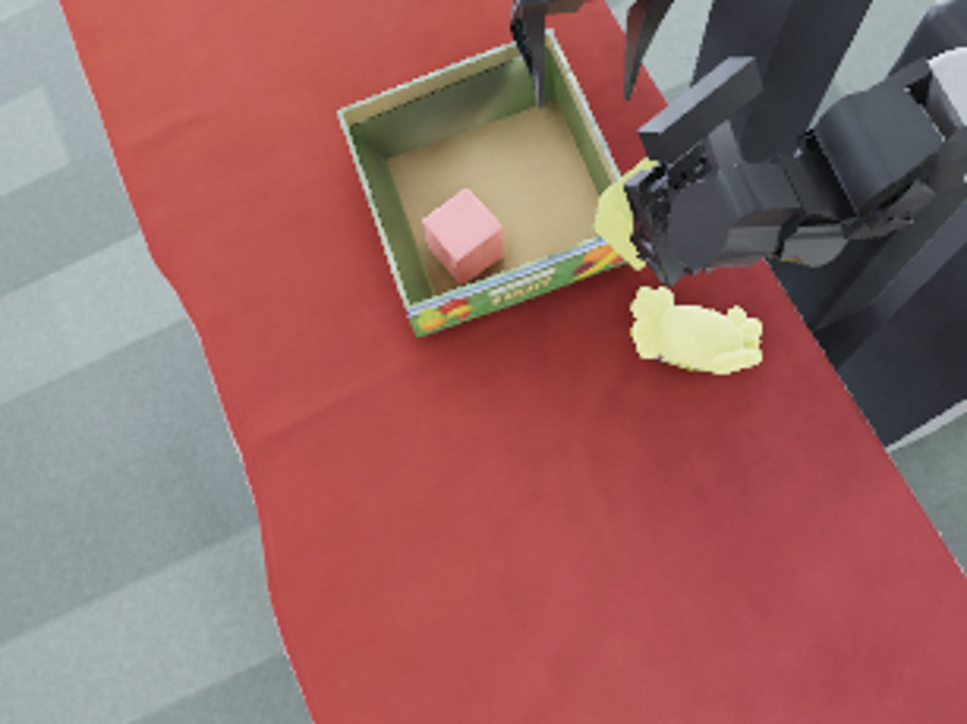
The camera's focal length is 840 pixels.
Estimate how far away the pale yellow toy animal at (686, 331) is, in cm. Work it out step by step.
Actual size ≈ 12.4 cm
Edge pixels: (633, 317), (758, 350)
Apparent size = √((758 − 633)² + (350 − 317)²) = 129 px
Depth = focal length × actual size ÷ apparent size = 840 × 12.4 ÷ 129 = 80.7 cm
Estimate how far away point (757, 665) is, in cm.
76.2
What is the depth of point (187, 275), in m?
0.962
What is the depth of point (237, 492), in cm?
168.4
